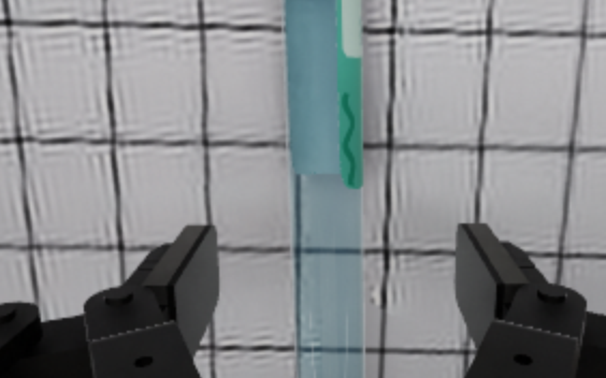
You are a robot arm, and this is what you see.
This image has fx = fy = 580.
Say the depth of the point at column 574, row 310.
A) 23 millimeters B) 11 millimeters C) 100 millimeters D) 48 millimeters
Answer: C
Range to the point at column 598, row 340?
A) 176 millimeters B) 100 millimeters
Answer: B
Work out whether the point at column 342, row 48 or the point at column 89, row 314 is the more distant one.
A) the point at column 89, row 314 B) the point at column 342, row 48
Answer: B
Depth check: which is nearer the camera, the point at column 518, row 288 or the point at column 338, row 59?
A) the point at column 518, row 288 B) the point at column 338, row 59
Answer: A
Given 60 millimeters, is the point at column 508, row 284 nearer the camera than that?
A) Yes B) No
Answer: B
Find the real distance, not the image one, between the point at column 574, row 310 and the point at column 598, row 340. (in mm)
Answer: 7 millimeters
